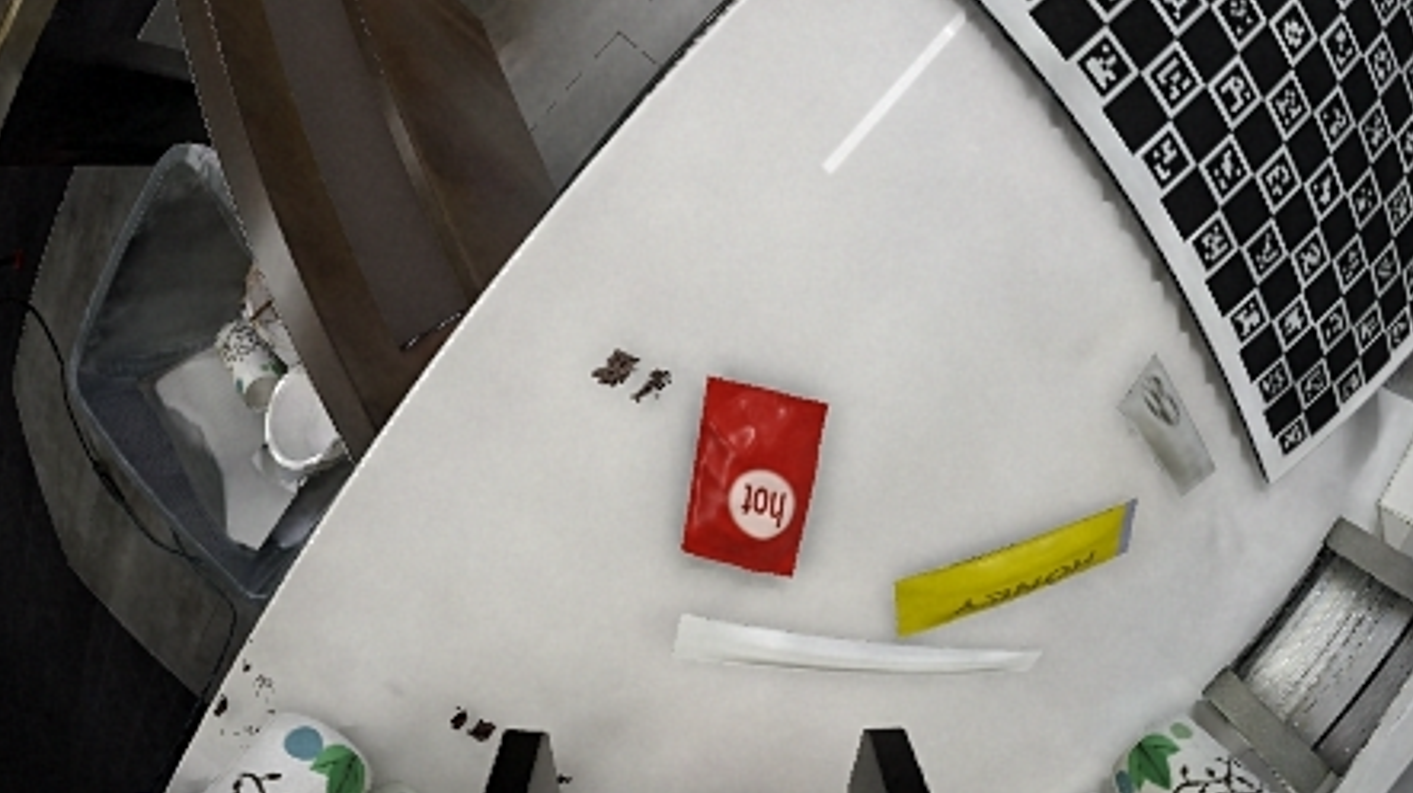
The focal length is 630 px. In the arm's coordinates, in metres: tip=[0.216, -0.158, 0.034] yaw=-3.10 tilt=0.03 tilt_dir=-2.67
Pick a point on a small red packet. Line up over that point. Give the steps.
Small red packet: at (724, 519)
Spot straight below the gripper: (687, 488)
Gap right in the image ~ 0.011 m
Gap up in the image ~ -0.004 m
Image right, in the arm's axes = (cos(yaw), sin(yaw)) = (cos(-3.10), sin(-3.10)) = (-0.999, -0.042)
Image up, in the arm's axes = (-sin(yaw), cos(yaw)) = (0.042, -0.999)
Move = gap right * image right + gap up * image up = 0.011 * (-0.999, -0.042) + (-0.004) * (0.042, -0.999) = (-0.011, 0.004) m
New position = tip + move = (0.216, -0.158) + (-0.011, 0.004) = (0.205, -0.154) m
Distance to move = sqrt((-0.011)**2 + 0.004**2) = 0.012 m
Already lined up (within 0.02 m)? 0.012 < 0.02, so yes
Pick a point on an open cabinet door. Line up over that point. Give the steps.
Open cabinet door: at (276, 27)
Spot straight below the gripper: (687, 488)
Gap right in the image ~ -0.228 m
Gap up in the image ~ 0.199 m
Image right, in the arm's axes = (cos(yaw), sin(yaw)) = (cos(-3.10), sin(-3.10)) = (-0.999, -0.042)
Image up, in the arm's axes = (-sin(yaw), cos(yaw)) = (0.042, -0.999)
Move = gap right * image right + gap up * image up = -0.228 * (-0.999, -0.042) + 0.199 * (0.042, -0.999) = (0.236, -0.189) m
New position = tip + move = (0.216, -0.158) + (0.236, -0.189) = (0.452, -0.347) m
Distance to move = sqrt(0.236**2 + (-0.189)**2) = 0.302 m
Already lined up (within 0.02 m)? 0.302 >= 0.02, so no
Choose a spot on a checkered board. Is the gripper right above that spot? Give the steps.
Checkered board: at (1312, 238)
Spot straight below the gripper: (687, 488)
Gap right in the image ~ 0.245 m
Gap up in the image ~ 0.090 m
Image right, in the arm's axes = (cos(yaw), sin(yaw)) = (cos(-3.10), sin(-3.10)) = (-0.999, -0.042)
Image up, in the arm's axes = (-sin(yaw), cos(yaw)) = (0.042, -0.999)
Move = gap right * image right + gap up * image up = 0.245 * (-0.999, -0.042) + 0.090 * (0.042, -0.999) = (-0.241, -0.100) m
New position = tip + move = (0.216, -0.158) + (-0.241, -0.100) = (-0.025, -0.258) m
Distance to move = sqrt((-0.241)**2 + (-0.100)**2) = 0.261 m
Lined up (within 0.02 m)? 0.261 >= 0.02, so no
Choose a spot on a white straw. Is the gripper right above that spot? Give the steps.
White straw: at (711, 641)
Spot straight below the gripper: (687, 488)
Gap right in the image ~ 0.008 m
Gap up in the image ~ -0.062 m
Image right, in the arm's axes = (cos(yaw), sin(yaw)) = (cos(-3.10), sin(-3.10)) = (-0.999, -0.042)
Image up, in the arm's axes = (-sin(yaw), cos(yaw)) = (0.042, -0.999)
Move = gap right * image right + gap up * image up = 0.008 * (-0.999, -0.042) + (-0.062) * (0.042, -0.999) = (-0.011, 0.062) m
New position = tip + move = (0.216, -0.158) + (-0.011, 0.062) = (0.205, -0.096) m
Distance to move = sqrt((-0.011)**2 + 0.062**2) = 0.063 m
Lined up (within 0.02 m)? 0.063 >= 0.02, so no
